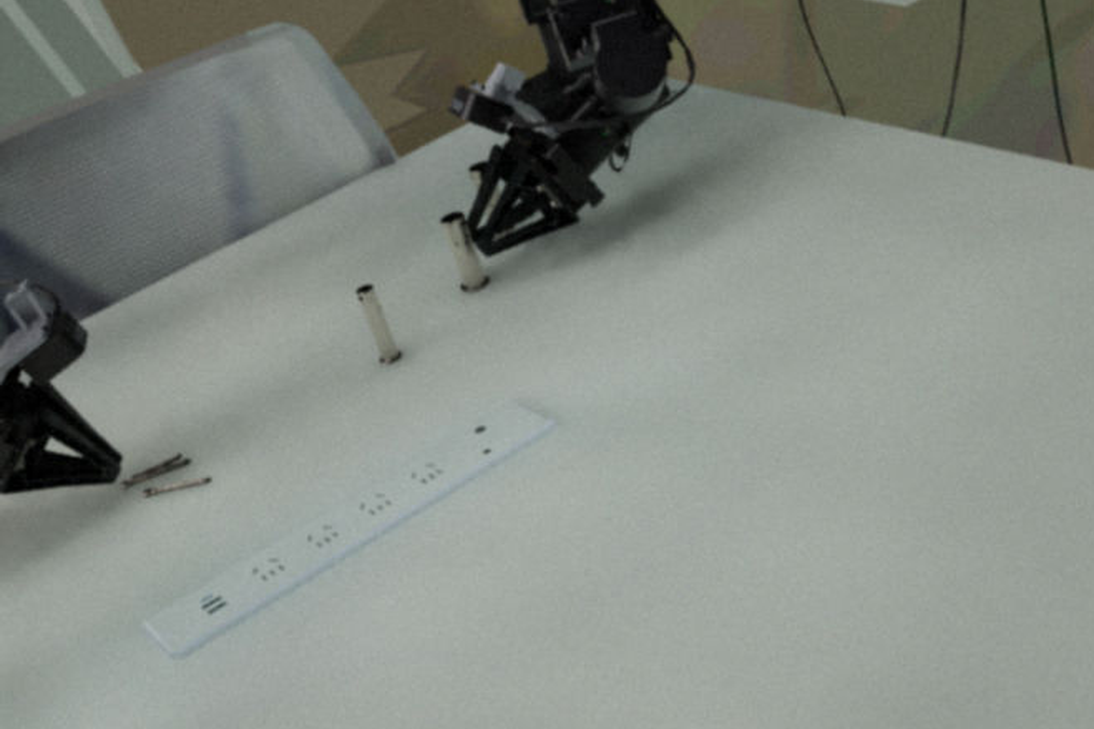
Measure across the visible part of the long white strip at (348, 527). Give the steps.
Real size ≈ 29.4 cm
Edge pixels: (157, 642), (541, 412)
Apparent size = √((541 − 157)² + (642 − 412)²) = 448 px
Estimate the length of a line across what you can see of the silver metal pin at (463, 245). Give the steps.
Real size ≈ 6.8 cm
Edge pixels: (453, 212), (477, 290)
Apparent size = √((477 − 453)² + (290 − 212)²) = 82 px
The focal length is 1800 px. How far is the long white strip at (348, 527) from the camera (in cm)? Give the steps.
Depth = focal length × real size / apparent size = 1800 × 29.4 / 448 = 118.1 cm
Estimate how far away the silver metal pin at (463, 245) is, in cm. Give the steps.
Depth = focal length × real size / apparent size = 1800 × 6.8 / 82 = 149.3 cm
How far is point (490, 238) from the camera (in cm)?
147.0
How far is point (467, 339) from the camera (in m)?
1.412
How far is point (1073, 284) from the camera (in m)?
1.222
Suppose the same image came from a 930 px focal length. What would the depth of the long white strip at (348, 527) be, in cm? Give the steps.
Depth = focal length × real size / apparent size = 930 × 29.4 / 448 = 61.0 cm
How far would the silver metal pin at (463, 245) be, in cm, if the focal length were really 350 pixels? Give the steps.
Depth = focal length × real size / apparent size = 350 × 6.8 / 82 = 29.0 cm
